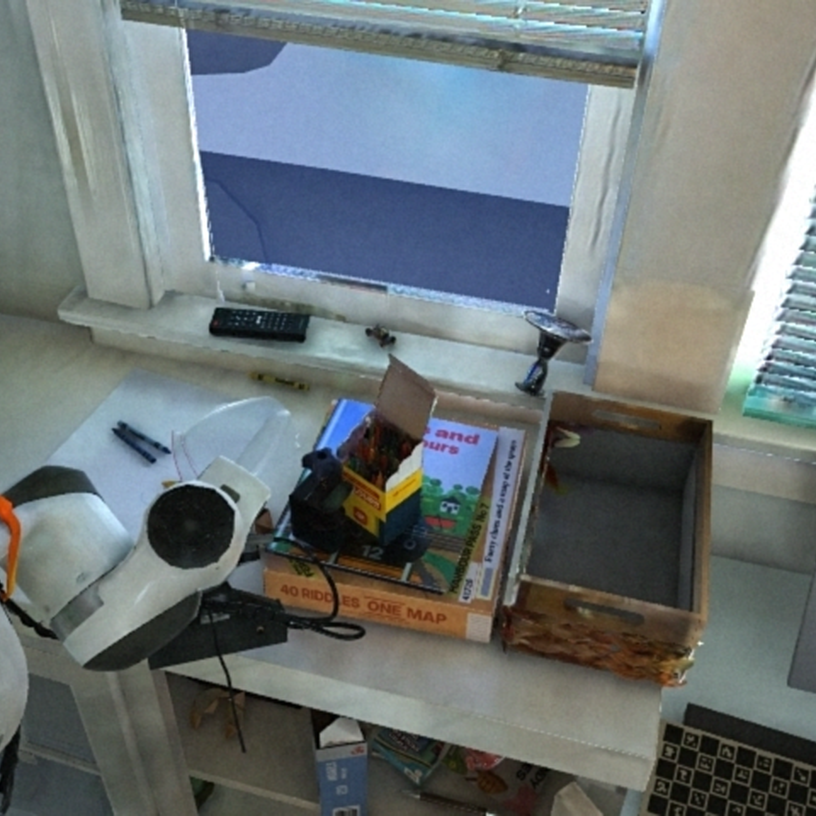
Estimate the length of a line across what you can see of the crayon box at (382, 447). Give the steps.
Real size ≈ 19.7 cm
Edges: (370, 535), (396, 359)
Size in pixels = √((396 - 370)² + (535 - 359)²) = 178 px
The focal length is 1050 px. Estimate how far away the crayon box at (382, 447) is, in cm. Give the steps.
Distance = focal length · real size / size in pixels = 1050 · 19.7 / 178 = 116.2 cm
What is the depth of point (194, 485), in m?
0.85
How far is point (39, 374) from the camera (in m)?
1.45
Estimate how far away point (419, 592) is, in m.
1.10
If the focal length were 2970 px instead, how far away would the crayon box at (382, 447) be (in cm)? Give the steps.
Distance = focal length · real size / size in pixels = 2970 · 19.7 / 178 = 328.7 cm
